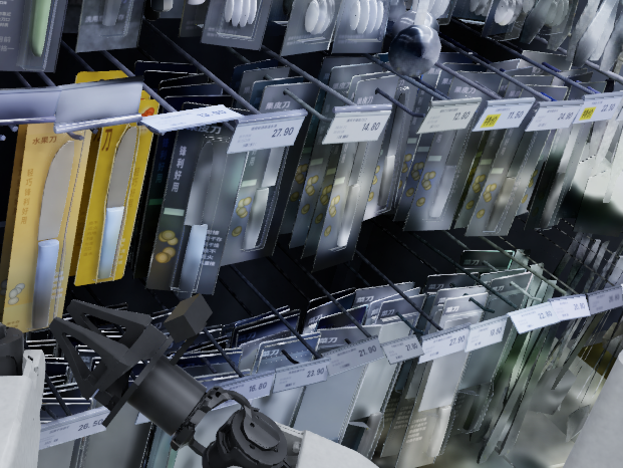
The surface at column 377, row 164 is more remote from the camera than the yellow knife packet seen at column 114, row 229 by 329mm.
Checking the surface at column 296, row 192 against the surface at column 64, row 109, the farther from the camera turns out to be the surface at column 296, row 192.
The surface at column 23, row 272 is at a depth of 1104mm.
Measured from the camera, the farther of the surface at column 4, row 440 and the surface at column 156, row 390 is the surface at column 156, row 390.
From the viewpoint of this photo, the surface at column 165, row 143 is 1170mm away.
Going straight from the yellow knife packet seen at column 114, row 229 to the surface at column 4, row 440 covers 461mm.
